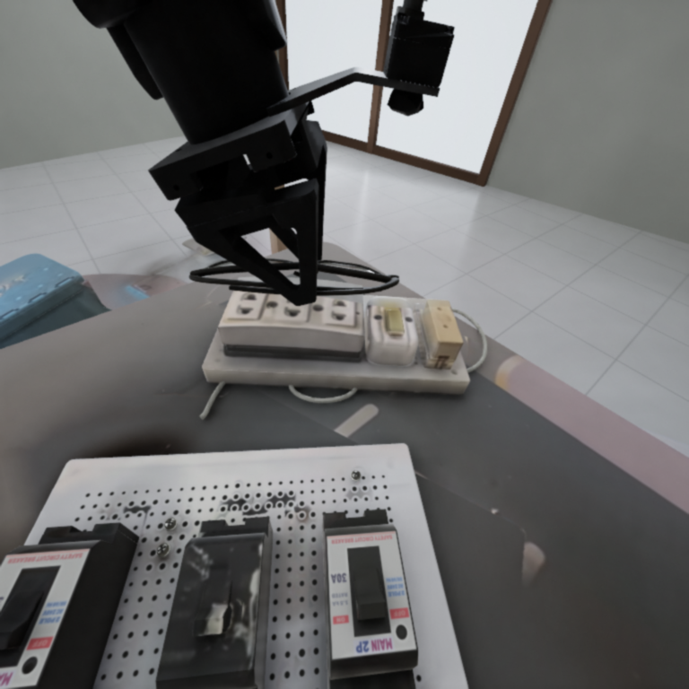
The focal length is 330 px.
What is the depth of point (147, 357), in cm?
26.1
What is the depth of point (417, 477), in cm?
20.7
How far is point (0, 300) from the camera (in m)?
0.457
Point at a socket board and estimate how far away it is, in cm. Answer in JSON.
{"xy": [257, 322], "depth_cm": 23.2}
